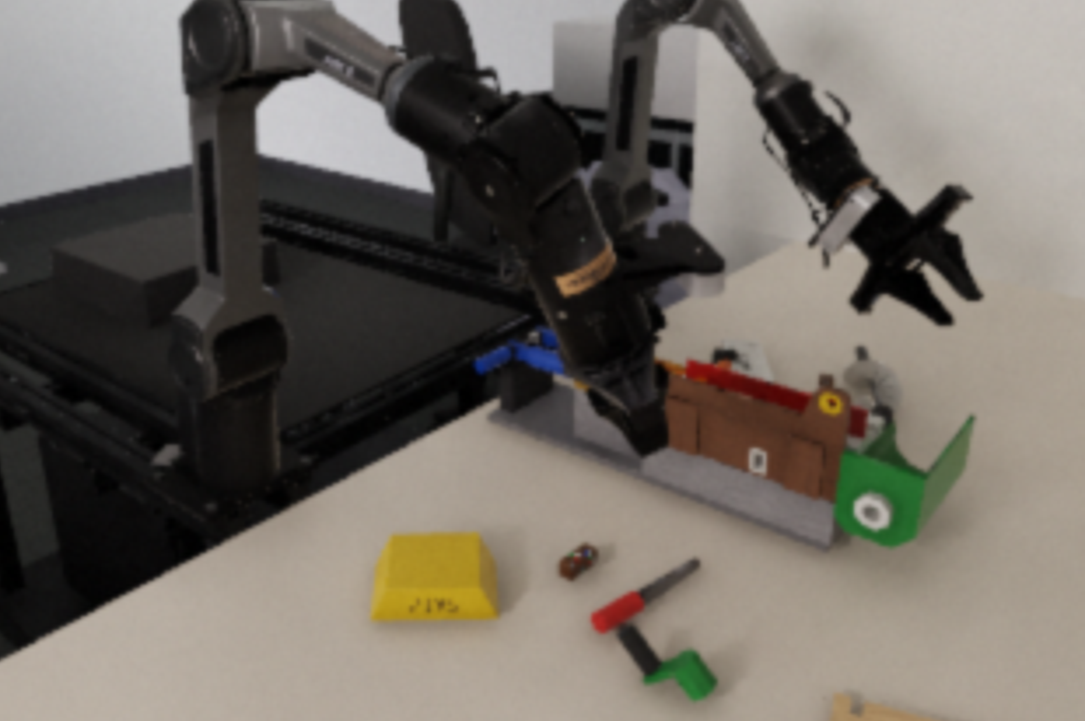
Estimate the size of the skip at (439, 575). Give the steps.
Real span ≈ 9.6 cm
Opposite edges: (375, 575), (496, 575)
Span in the image = 496 - 375 = 121 px
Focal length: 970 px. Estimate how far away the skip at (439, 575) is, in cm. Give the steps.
Depth = focal length * real span / span in the image = 970 * 9.6 / 121 = 77.0 cm
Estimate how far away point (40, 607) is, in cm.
154.6
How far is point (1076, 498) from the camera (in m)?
0.872
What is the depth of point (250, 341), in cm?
83.7
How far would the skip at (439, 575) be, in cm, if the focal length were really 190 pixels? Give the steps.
Depth = focal length * real span / span in the image = 190 * 9.6 / 121 = 15.1 cm
